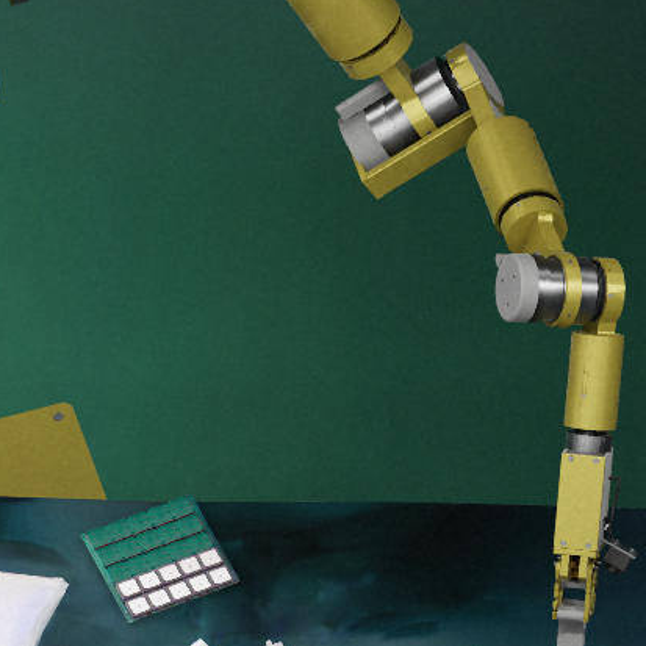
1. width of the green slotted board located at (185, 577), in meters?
0.12 metres.
